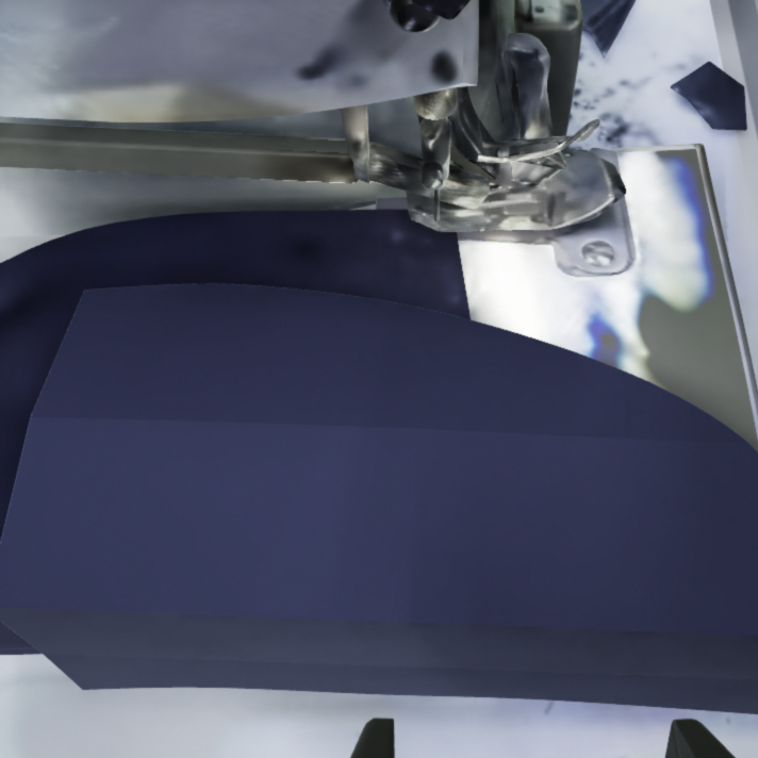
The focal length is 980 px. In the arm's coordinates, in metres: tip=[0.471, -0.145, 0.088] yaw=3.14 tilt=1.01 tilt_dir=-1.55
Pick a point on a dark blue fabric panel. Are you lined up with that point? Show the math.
Dark blue fabric panel: at (514, 547)
Where the gripper would land if lowered vertically: below the image
Error right in the image ≈ 0.004 m
Error up in the image ≈ 0.046 m
Image right, in the arm's axes = (cos(yaw), sin(yaw)) = (cos(3.14), sin(3.14)) = (-1.000, 0.002)
Image up, in the arm's axes = (-sin(yaw), cos(yaw)) = (-0.002, -1.000)
Move = error right · image right + error up · image up = 0.004 · (-1.000, 0.002) + 0.046 · (-0.002, -1.000) = (-0.004, -0.046) m
Goal = tip + move = (0.471, -0.145) + (-0.004, -0.046) = (0.467, -0.191) m
Length of the move = √((-0.004)² + (-0.046)²) = 0.046 m
Lined up (within 0.02 m)? 0.046 ≥ 0.02, so no
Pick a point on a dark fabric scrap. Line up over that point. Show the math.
Dark fabric scrap: at (701, 84)
Where the gripper would land if lowered vertically: below the image
Error right in the image ≈ 0.099 m
Error up in the image ≈ 0.284 m
Image right, in the arm's axes = (cos(yaw), sin(yaw)) = (cos(3.14), sin(3.14)) = (-1.000, 0.002)
Image up, in the arm's axes = (-sin(yaw), cos(yaw)) = (-0.002, -1.000)
Move = error right · image right + error up · image up = 0.099 · (-1.000, 0.002) + 0.284 · (-0.002, -1.000) = (-0.100, -0.284) m
Goal = tip + move = (0.471, -0.145) + (-0.100, -0.284) = (0.371, -0.429) m
Length of the move = √((-0.100)² + (-0.284)²) = 0.301 m
Lined up before the move (within 0.02 m)? 0.301 ≥ 0.02, so no
